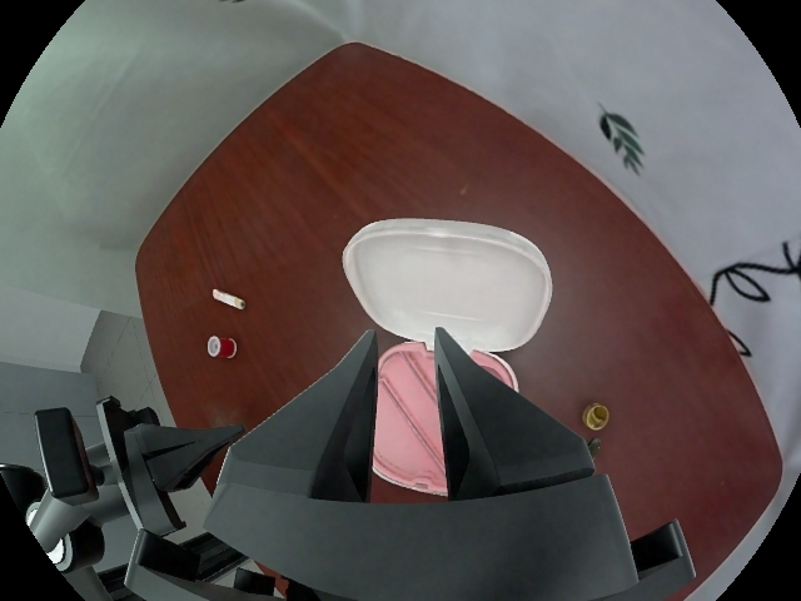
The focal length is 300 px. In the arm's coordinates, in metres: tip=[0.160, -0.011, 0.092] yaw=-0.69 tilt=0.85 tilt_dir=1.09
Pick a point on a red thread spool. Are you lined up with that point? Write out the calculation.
Red thread spool: at (215, 346)
Going straight down, the gripper lands at: (440, 351)
Offset right in the picture ≈ -0.251 m
Offset up in the picture ≈ 0.007 m
Picture right, in the arm's axes = (cos(yaw), sin(yaw)) = (cos(-0.69), sin(-0.69)) = (0.771, -0.637)
Picture up, in the arm's axes = (-sin(yaw), cos(yaw)) = (0.637, 0.771)
Move = offset right × picture right + offset up × picture up = -0.251 × (0.771, -0.637) + 0.007 × (0.637, 0.771) = (-0.189, 0.165) m
New position = tip + move = (0.160, -0.011) + (-0.189, 0.165) = (-0.029, 0.154) m
Distance to move = √((-0.189)² + 0.165²) = 0.251 m
Lined up (within 0.02 m)? 0.251 ≥ 0.02, so no
